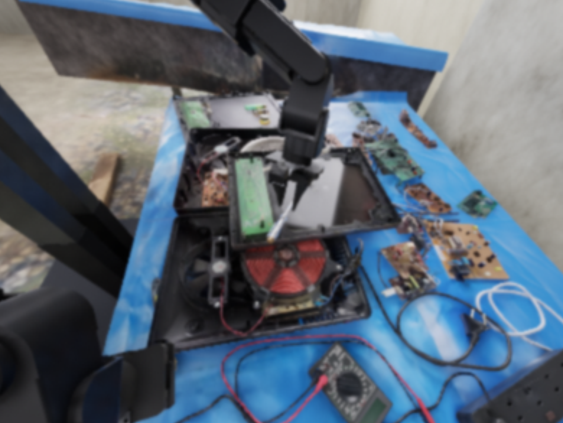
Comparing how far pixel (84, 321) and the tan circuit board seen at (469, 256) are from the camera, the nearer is pixel (84, 321).
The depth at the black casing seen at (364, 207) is 0.520 m.
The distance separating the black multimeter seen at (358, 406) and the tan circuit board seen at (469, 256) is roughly 0.450 m.
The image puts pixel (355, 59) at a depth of 1.092 m.
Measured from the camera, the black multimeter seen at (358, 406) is 0.312 m away.
